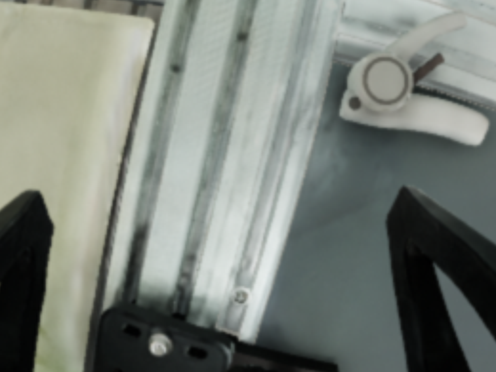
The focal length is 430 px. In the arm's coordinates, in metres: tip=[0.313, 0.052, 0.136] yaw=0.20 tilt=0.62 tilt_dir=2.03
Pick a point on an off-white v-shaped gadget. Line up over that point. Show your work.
Off-white v-shaped gadget: pixel (386, 88)
Spot straight below the gripper: (254, 161)
Offset right in the image ≈ 0.058 m
Offset up in the image ≈ 0.034 m
Image right, in the arm's axes = (cos(yaw), sin(yaw)) = (cos(0.20), sin(0.20)) = (0.980, 0.199)
Image up, in the arm's axes = (-sin(yaw), cos(yaw)) = (-0.199, 0.980)
Move = offset right × image right + offset up × image up = 0.058 × (0.980, 0.199) + 0.034 × (-0.199, 0.980) = (0.050, 0.045) m
Target = tip + move = (0.313, 0.052) + (0.050, 0.045) = (0.363, 0.097) m
Distance to move = √(0.050² + 0.045²) = 0.067 m
Lined up to begin with (within 0.02 m)? 0.067 ≥ 0.02, so no
